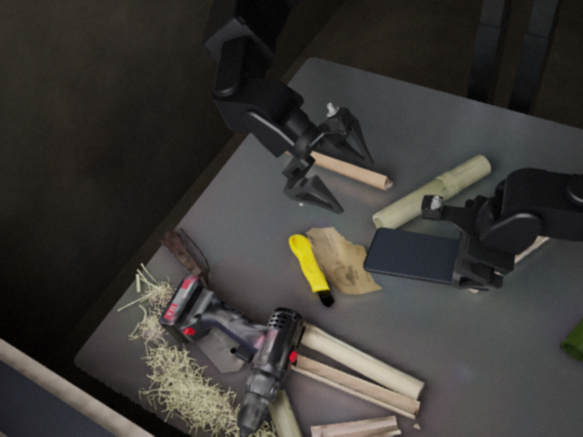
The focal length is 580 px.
| the split bamboo trough near column 408, row 405 distance from the black cordless drill near column 270, row 351 (millimetres) | 219 |
| camera range to the black cordless drill near column 270, row 351 (millimetres) | 850 |
| depth of the split bamboo trough near column 408, row 405 (millimetres) | 855 |
| additional distance the pale bamboo tube near column 458, row 182 beyond the dark phone near column 397, row 249 (millimetres) | 172 |
| the tan sandpaper sheet near column 344, row 254 vs the spot at column 305, row 391 nearer | spot at column 305, row 391 |
| the spot at column 392, row 414 depth value (millimetres) | 859 |
| the spot at column 391, row 319 or the spot at column 544, row 67 farther away | spot at column 544, row 67 |
| range to the spot at column 190, row 381 (millimetres) | 881 |
